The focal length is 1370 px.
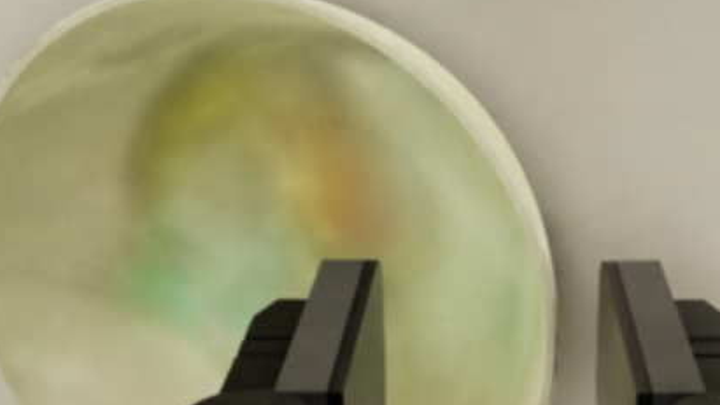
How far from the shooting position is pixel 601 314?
0.16 meters

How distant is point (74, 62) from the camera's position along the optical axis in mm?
182

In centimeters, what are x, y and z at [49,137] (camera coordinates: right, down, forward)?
(-4.2, -0.9, 19.2)

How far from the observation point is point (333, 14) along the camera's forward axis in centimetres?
15.8

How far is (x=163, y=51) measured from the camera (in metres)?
0.19

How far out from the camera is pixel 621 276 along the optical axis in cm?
15.3

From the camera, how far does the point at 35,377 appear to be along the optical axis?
197 mm

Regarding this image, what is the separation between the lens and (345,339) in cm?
14.1

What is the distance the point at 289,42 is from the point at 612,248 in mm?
54

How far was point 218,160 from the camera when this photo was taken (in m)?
0.21

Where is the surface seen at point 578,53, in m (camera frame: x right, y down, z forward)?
(0.030, -0.021, 0.188)

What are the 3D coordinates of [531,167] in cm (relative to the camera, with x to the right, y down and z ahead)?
(2.5, -0.5, 19.6)

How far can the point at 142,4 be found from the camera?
17.0 centimetres
